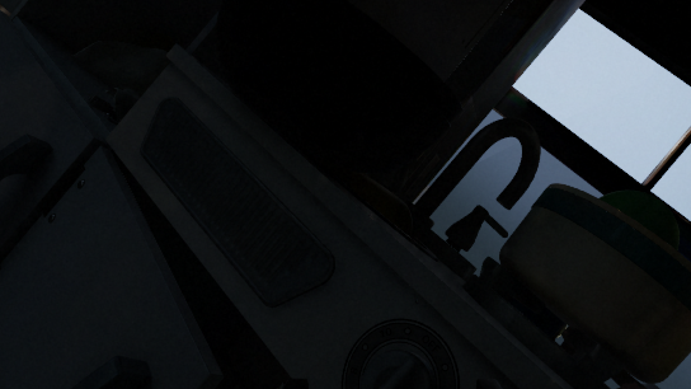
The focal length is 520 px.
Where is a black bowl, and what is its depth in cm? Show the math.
Pixel: (389, 125)
Edge pixels: (218, 14), (415, 157)
Size in the image = √((415 - 218)² + (157 - 14)²) = 243 px
Real size ≈ 14.1 cm
Depth = focal length · real size / size in the image = 520 · 14.1 / 243 = 30.2 cm
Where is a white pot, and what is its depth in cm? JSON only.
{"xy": [615, 291], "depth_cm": 26.2}
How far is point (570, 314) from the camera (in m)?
0.27
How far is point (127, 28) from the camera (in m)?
0.59
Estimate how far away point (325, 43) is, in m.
0.27
